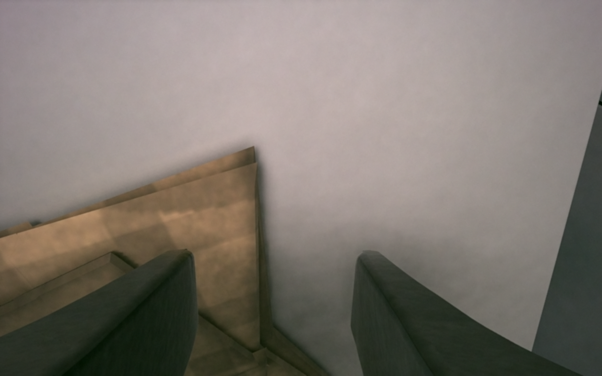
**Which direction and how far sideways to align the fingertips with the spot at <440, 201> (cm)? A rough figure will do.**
right by 6

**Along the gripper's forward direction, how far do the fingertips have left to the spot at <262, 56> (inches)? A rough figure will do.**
1

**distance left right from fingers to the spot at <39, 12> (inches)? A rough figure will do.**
left by 2

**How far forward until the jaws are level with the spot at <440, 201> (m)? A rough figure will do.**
0.06

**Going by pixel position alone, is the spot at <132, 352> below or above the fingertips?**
below

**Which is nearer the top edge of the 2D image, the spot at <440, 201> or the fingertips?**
the spot at <440, 201>

